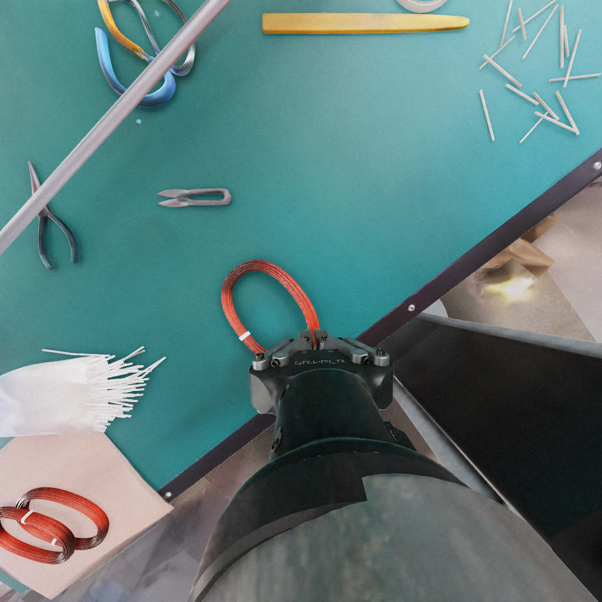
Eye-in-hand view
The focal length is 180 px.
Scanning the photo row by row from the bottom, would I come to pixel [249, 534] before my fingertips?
Yes
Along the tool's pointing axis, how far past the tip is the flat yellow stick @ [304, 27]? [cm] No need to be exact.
2 cm
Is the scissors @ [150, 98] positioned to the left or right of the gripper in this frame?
Left
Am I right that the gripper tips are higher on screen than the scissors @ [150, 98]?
No
